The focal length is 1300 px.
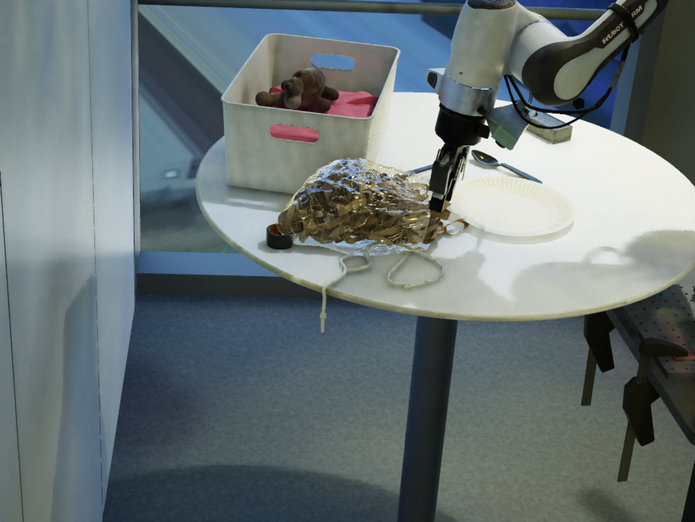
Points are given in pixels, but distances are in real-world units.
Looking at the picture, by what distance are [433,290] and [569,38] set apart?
1.410ft

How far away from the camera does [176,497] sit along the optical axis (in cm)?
322.8

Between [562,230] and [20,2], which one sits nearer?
[20,2]

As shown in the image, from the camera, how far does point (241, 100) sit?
7.704 ft

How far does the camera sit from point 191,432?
3469 millimetres

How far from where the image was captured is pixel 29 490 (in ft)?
6.366

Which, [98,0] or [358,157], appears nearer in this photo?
[358,157]

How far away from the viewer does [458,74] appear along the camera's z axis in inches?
77.29

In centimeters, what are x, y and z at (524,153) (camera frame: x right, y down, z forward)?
(33.9, -20.5, 249.0)

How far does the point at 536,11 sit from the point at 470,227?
5.783ft

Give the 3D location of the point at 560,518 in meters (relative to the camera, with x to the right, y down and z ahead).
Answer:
(0.533, 0.643, 3.255)

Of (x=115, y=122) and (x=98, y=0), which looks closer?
(x=98, y=0)

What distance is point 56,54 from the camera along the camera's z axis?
211.0cm

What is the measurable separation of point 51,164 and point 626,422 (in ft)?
6.862

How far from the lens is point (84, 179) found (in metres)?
2.556

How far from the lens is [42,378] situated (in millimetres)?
2045

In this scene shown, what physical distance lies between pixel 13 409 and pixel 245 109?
0.691 m

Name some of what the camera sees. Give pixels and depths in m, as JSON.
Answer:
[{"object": "white plate", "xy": [514, 212], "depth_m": 2.257}, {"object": "brown plush toy", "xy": [315, 88], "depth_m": 2.377}, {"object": "black spoon", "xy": [488, 159], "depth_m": 2.443}, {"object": "cable", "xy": [322, 316], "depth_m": 1.997}]
